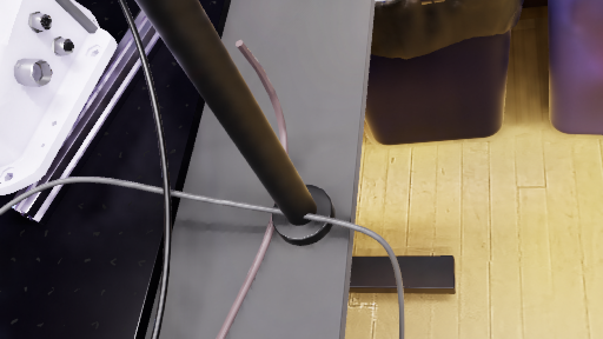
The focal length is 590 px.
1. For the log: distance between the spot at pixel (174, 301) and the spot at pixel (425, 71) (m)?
Around 0.859 meters.
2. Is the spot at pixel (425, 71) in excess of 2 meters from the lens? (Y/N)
N
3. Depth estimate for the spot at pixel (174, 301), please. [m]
0.450 meters or so.
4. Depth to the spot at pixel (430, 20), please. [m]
Looks like 1.036 meters.
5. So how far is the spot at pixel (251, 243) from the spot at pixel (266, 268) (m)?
Around 0.026 meters.
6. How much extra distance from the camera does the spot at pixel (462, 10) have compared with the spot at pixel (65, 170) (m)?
0.478 meters farther.
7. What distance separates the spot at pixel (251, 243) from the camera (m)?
Roughly 0.457 meters from the viewpoint.
